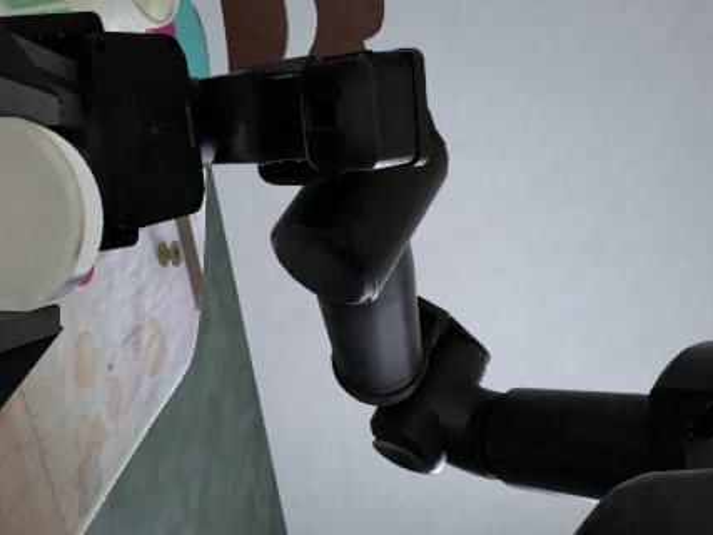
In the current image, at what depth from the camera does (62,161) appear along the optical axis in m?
0.139

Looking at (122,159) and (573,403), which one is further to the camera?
(573,403)

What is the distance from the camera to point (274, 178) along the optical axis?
40.1cm

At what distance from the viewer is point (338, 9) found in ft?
3.019

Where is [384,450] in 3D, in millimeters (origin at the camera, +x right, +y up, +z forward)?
(26, -167, 621)

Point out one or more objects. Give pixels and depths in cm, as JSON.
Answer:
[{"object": "ruler", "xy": [184, 236], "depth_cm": 58.0}]

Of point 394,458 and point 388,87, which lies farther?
point 394,458

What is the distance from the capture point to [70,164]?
0.458ft

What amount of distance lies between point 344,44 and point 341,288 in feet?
1.965

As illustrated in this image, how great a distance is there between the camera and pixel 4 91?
0.421 feet

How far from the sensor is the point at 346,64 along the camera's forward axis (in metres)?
0.254

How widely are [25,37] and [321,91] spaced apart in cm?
11.6

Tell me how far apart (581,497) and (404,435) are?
0.149m

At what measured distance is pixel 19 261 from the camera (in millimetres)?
153

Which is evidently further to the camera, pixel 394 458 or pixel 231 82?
pixel 394 458

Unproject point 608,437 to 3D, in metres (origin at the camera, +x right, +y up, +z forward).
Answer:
(0.179, -0.120, 0.483)

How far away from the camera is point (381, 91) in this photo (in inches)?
9.83

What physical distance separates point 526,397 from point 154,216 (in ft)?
1.232
